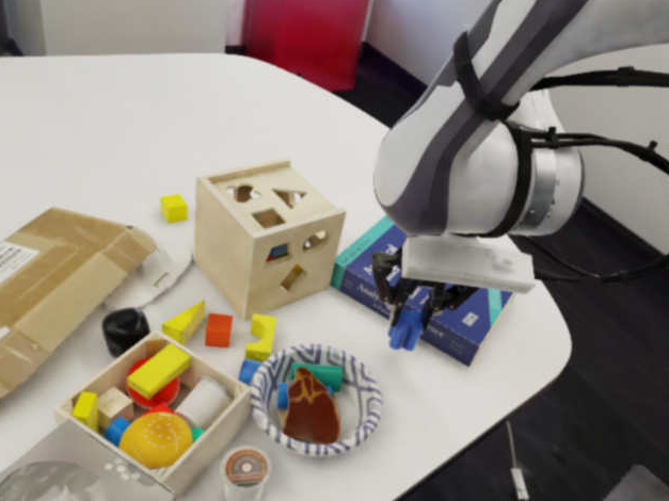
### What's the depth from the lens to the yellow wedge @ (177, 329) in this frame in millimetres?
710 mm

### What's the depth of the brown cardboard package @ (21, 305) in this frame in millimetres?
662 mm

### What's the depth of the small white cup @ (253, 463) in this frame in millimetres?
574 mm

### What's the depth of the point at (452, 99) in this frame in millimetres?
393 mm

